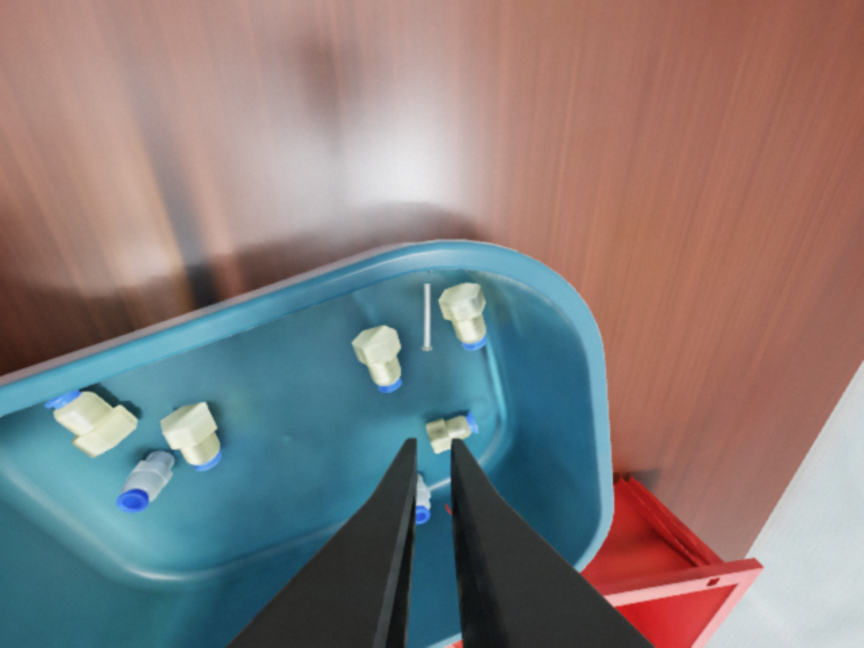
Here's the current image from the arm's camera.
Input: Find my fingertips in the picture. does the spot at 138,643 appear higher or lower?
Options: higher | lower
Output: lower
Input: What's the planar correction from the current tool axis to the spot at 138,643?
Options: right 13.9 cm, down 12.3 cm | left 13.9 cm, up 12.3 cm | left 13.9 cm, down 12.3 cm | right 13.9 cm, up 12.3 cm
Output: left 13.9 cm, down 12.3 cm
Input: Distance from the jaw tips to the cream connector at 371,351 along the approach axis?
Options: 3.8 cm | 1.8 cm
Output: 3.8 cm
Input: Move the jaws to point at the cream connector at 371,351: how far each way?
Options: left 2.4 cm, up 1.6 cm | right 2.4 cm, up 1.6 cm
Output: left 2.4 cm, up 1.6 cm
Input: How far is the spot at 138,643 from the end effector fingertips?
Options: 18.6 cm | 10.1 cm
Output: 18.6 cm
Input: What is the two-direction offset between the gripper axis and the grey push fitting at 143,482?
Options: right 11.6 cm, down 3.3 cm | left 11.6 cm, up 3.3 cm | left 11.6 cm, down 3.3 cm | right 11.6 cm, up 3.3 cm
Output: left 11.6 cm, down 3.3 cm
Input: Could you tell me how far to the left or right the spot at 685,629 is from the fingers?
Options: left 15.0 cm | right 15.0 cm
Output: right 15.0 cm
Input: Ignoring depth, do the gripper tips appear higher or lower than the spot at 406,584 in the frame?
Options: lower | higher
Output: higher
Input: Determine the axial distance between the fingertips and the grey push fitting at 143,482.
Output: 1.8 cm
